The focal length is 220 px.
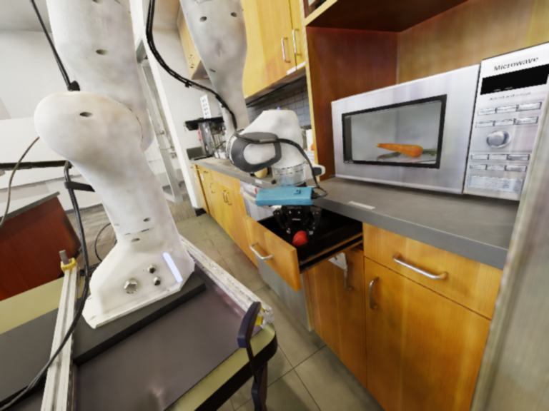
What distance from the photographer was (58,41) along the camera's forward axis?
1.077 feet

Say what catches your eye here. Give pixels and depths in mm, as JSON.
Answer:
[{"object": "cabinet door", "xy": [344, 319], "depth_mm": 806}]

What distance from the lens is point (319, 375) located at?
0.983 metres

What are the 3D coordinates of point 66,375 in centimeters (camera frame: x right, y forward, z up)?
(-29.0, 30.2, -23.8)

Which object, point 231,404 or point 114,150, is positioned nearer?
point 114,150

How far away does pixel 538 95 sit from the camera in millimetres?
358

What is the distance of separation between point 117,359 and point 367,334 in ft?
2.254

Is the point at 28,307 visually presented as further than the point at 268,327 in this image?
Yes

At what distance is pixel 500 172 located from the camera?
424mm

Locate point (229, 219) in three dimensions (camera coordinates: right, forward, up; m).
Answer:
(-0.428, 2.043, -0.131)

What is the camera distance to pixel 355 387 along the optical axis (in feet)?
3.007

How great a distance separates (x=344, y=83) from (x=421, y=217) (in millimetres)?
595

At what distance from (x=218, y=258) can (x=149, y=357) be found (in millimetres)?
1795

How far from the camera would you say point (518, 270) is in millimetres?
177

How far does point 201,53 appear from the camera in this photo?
0.411 m

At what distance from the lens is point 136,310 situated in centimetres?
41.4

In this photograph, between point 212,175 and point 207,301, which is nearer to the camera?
point 207,301

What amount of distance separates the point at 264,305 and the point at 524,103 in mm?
564
